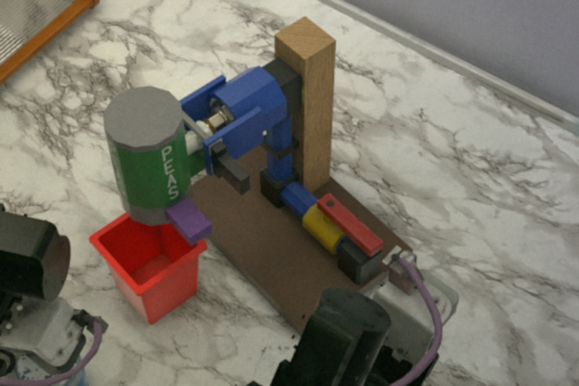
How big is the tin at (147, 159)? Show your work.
Real span: about 13.8 cm
Edges: (138, 86), (156, 224)
Apparent span = sqrt((156 - 138)^2 + (224 - 86)^2) = 139 px
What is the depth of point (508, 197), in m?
1.122
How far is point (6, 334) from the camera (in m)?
0.887
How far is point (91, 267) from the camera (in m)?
1.110
